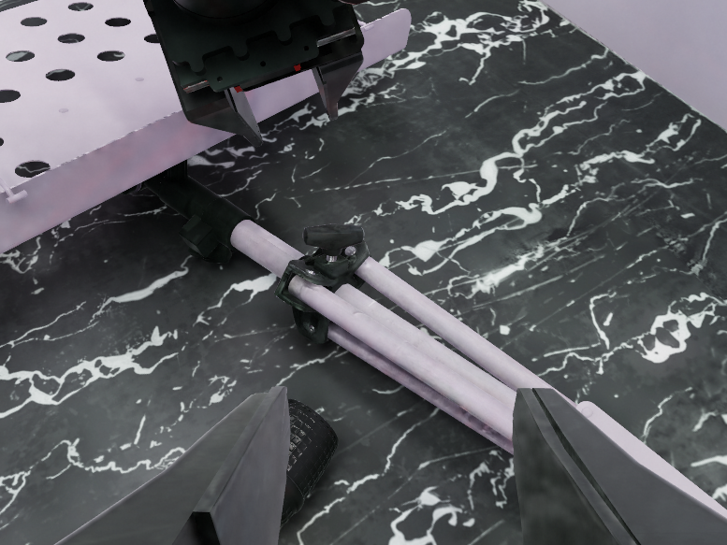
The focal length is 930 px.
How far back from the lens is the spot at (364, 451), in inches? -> 20.1 inches
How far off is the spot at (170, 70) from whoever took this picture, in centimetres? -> 43.0 centimetres
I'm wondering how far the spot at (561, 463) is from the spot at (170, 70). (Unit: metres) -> 0.359 metres
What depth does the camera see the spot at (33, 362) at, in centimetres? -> 54.6 centimetres
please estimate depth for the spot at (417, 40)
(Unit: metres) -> 0.751 metres
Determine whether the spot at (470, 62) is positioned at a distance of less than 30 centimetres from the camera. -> nope
